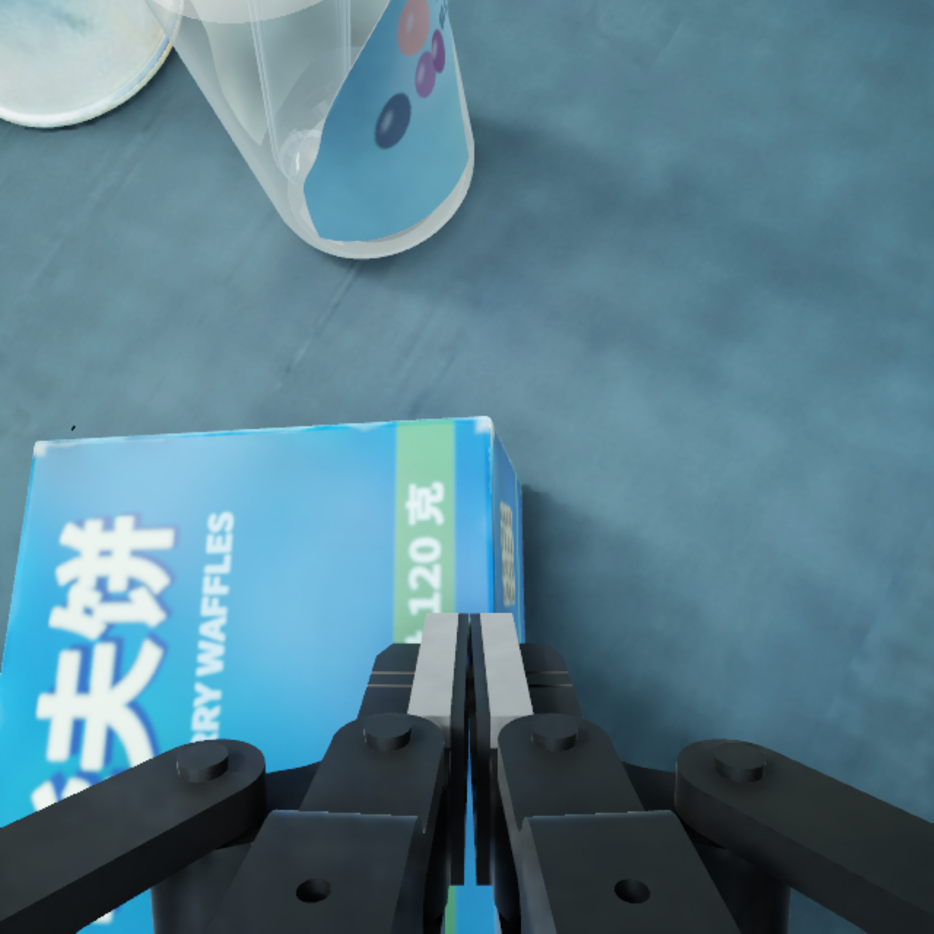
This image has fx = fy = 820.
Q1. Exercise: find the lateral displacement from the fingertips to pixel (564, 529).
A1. Right by 23 millimeters.

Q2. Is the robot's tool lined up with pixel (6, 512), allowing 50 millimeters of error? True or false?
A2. False.

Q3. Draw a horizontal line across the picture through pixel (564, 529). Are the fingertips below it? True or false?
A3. True.

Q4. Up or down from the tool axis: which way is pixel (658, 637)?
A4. Down.

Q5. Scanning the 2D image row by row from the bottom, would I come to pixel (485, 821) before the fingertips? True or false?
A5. True.

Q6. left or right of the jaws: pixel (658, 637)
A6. Right.

